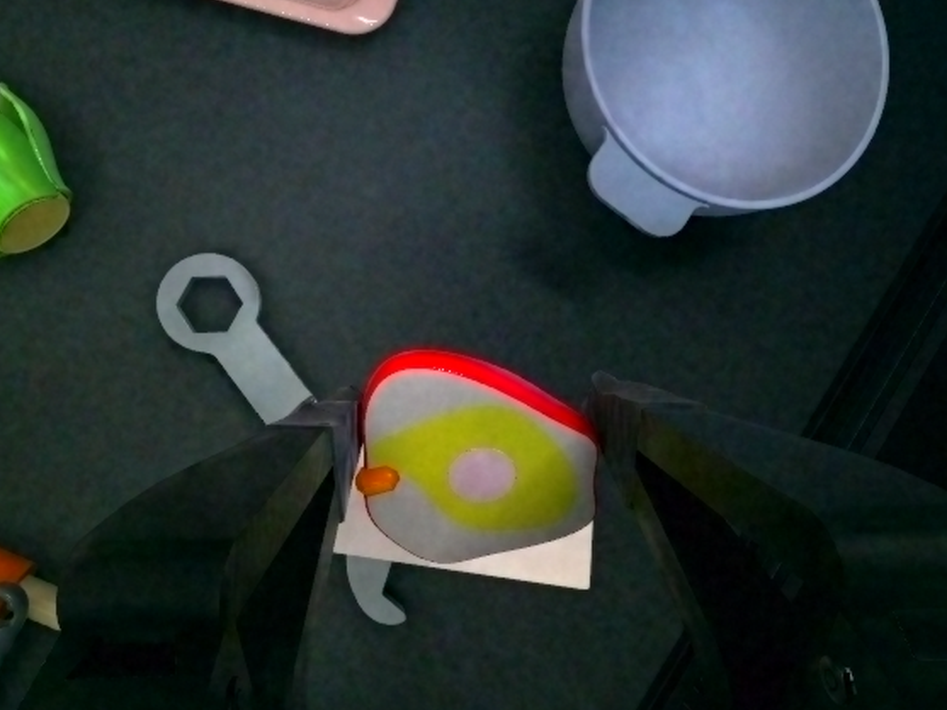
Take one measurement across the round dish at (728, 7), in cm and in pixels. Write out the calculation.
True span ≈ 12.3 cm
Edge pixels: (562, 70), (888, 70)
Span in pixels = 888 - 562 = 326 px
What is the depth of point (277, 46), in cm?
25.2
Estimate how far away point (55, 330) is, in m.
0.234
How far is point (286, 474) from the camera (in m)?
0.093
